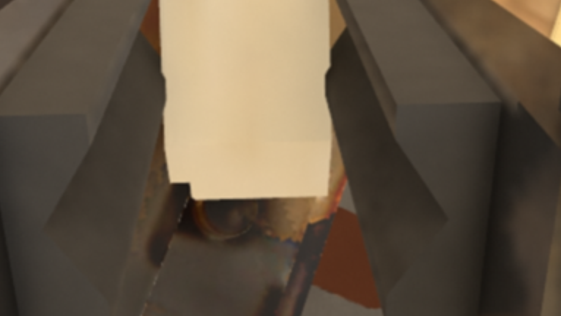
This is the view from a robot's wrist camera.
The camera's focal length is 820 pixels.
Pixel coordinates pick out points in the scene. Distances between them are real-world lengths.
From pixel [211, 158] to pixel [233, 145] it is 0.4 centimetres.
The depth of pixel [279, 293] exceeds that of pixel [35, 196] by 12.4 centimetres.
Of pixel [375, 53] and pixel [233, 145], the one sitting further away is pixel [233, 145].
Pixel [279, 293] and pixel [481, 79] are 12.8 centimetres apart.
